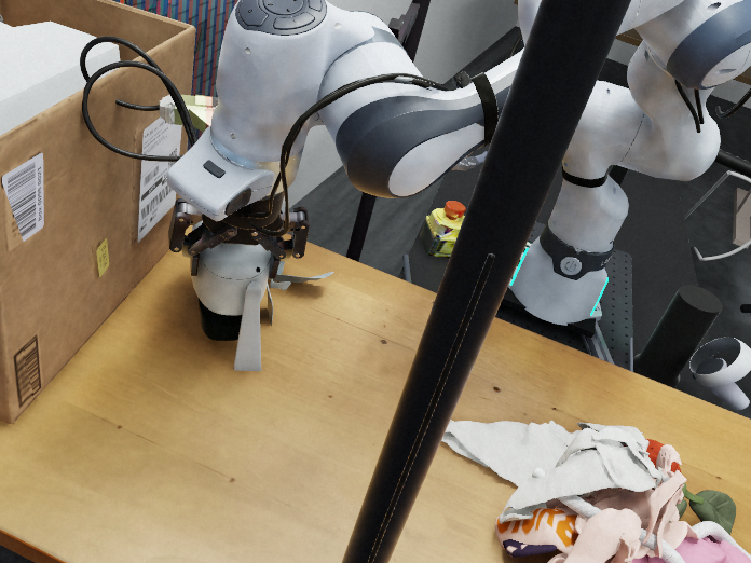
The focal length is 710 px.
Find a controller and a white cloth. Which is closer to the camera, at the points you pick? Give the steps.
Controller: at (726, 387), depth: about 112.5 cm
White cloth: at (573, 470), depth: about 69.8 cm
Compare the depths: 69.8 < 112.5
Closer to the camera: white cloth
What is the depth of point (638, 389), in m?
0.975
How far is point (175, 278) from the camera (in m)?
0.954
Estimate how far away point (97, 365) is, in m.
0.807
